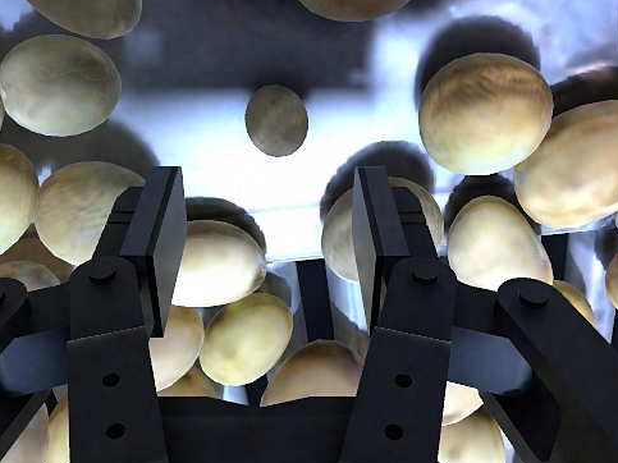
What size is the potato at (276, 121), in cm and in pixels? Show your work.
Real size ≈ 2.3 cm
Edges: (276, 84), (276, 157)
Size in pixels = 157 - 84 = 73 px
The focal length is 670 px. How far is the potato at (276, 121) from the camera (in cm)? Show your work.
Distance = focal length · real size / size in pixels = 670 · 2.3 / 73 = 21.1 cm
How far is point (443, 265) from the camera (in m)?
0.127
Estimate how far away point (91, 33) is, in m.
0.184
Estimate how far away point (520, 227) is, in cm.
22.0
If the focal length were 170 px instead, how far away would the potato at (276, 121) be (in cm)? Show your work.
Distance = focal length · real size / size in pixels = 170 · 2.3 / 73 = 5.4 cm
